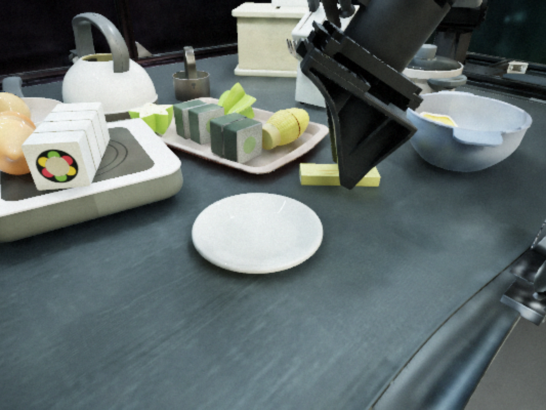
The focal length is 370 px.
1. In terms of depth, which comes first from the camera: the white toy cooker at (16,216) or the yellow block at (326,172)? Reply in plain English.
Between the white toy cooker at (16,216) and the yellow block at (326,172), the one that comes first in depth is the white toy cooker.
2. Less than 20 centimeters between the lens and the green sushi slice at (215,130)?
No
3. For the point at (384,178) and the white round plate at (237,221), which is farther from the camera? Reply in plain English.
In this photo, of the point at (384,178) and the white round plate at (237,221), the more distant one is the point at (384,178).
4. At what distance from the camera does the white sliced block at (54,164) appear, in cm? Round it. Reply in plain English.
The white sliced block at (54,164) lies at roughly 27 centimeters from the camera.
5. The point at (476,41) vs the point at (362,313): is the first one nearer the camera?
No
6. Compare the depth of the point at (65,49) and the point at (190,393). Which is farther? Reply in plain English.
Of the two, the point at (65,49) and the point at (190,393), the farther is the point at (65,49).
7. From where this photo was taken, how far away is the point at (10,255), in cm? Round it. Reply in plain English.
The estimated depth of the point at (10,255) from the camera is 27 centimeters.
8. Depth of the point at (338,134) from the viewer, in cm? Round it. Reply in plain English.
Seen from the camera, the point at (338,134) lies at a depth of 30 centimeters.
